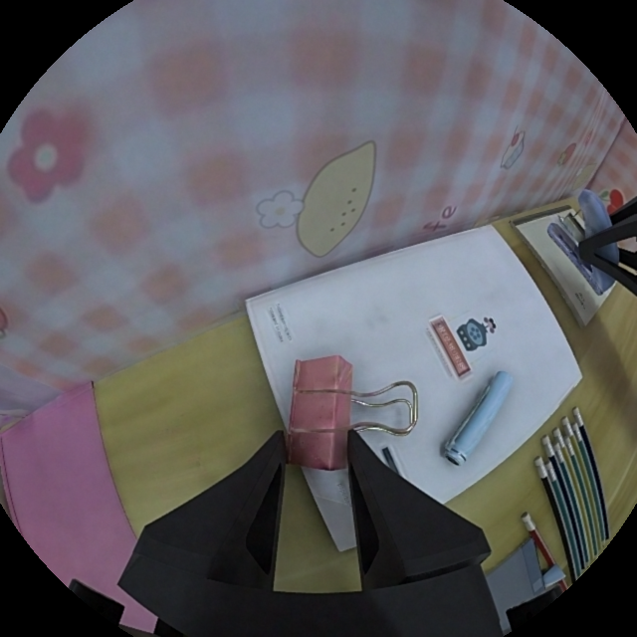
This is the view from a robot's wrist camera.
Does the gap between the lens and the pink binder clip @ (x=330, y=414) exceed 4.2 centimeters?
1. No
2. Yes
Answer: 2. Yes
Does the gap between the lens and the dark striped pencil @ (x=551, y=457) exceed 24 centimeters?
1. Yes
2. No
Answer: 2. No
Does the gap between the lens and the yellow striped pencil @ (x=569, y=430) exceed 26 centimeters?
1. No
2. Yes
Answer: 1. No
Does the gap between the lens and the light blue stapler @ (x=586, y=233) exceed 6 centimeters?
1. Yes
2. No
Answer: 1. Yes
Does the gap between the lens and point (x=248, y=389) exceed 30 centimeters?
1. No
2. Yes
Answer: 1. No
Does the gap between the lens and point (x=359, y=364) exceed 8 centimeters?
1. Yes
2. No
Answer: 1. Yes
